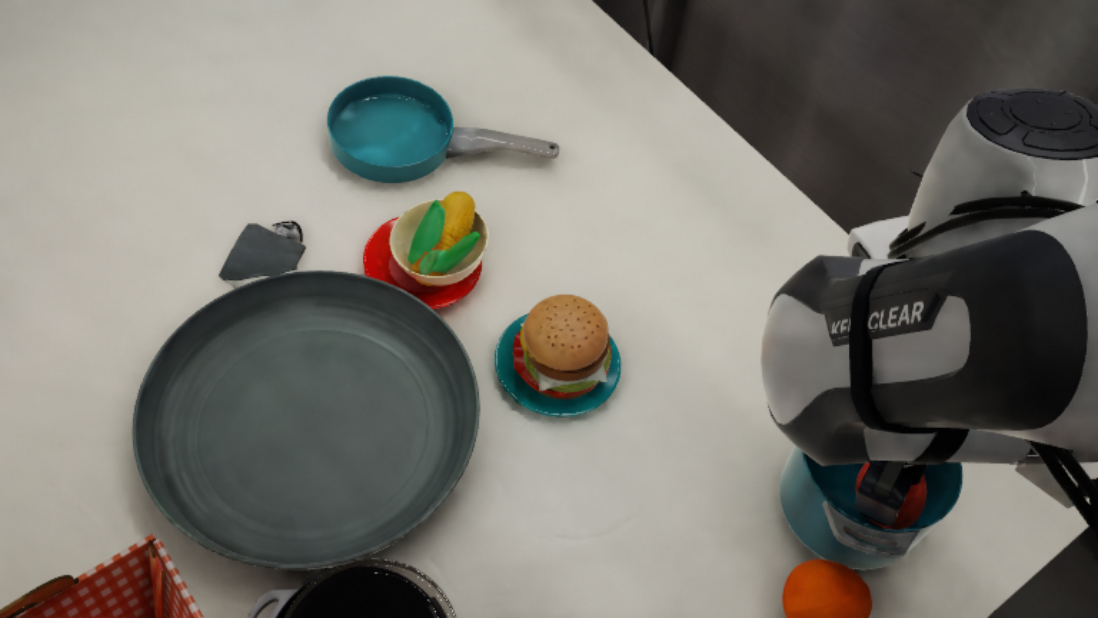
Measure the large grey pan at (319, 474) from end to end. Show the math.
Actual size ~ 25.0 cm
Edge pixels: (133, 419), (478, 419)
Size in the image = 478 - 133 = 345 px
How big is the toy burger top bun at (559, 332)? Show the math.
Actual size ~ 6.4 cm
Edge pixels: (523, 332), (607, 332)
Size in the image = 607 - 523 = 84 px
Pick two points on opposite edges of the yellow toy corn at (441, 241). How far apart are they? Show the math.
Actual size ~ 7.8 cm
Edge pixels: (420, 274), (471, 197)
Size in the image = sqrt((471 - 420)**2 + (274 - 197)**2) = 92 px
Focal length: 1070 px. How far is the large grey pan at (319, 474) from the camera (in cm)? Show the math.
Depth = focal length * actual size / size in the image = 1070 * 25.0 / 345 = 77.5 cm
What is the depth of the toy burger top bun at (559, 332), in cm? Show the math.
Depth = focal length * actual size / size in the image = 1070 * 6.4 / 84 = 81.5 cm
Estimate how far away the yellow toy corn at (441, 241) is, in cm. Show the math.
Depth = focal length * actual size / size in the image = 1070 * 7.8 / 92 = 90.7 cm
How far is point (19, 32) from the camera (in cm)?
103.7
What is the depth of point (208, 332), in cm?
83.7
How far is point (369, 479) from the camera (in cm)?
78.9
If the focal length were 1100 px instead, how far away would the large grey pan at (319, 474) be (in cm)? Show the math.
Depth = focal length * actual size / size in the image = 1100 * 25.0 / 345 = 79.7 cm
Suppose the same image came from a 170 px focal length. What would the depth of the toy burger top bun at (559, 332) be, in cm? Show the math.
Depth = focal length * actual size / size in the image = 170 * 6.4 / 84 = 13.0 cm
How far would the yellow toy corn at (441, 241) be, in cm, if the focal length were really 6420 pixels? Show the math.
Depth = focal length * actual size / size in the image = 6420 * 7.8 / 92 = 544.3 cm
